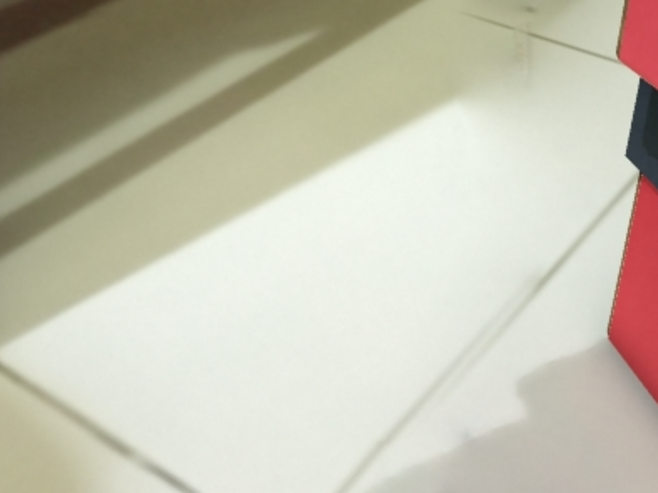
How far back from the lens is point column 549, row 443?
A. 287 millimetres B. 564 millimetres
A. 287 millimetres
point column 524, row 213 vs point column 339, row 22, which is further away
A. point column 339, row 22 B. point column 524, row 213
A. point column 339, row 22
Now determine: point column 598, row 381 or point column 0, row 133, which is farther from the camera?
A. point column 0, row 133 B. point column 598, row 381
A. point column 0, row 133
